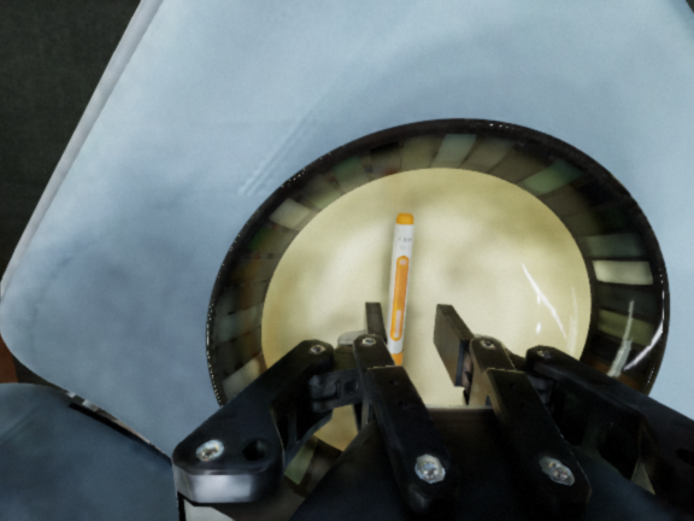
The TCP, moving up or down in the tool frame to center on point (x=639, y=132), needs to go 92 millimeters up.
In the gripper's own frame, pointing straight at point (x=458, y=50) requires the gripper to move up.
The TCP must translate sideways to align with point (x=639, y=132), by 123 millimeters right.
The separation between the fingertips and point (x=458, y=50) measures 131 millimeters.
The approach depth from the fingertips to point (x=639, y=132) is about 30 millimeters.
